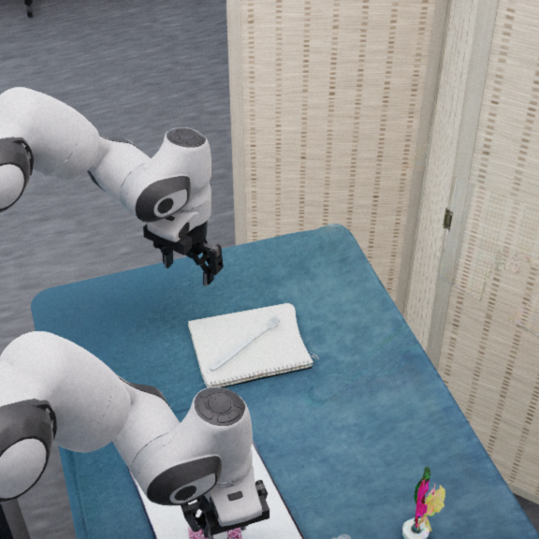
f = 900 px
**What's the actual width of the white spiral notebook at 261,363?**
around 0.21 m

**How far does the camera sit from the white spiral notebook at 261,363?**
around 1.74 m

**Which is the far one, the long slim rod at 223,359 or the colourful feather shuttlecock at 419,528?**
the long slim rod

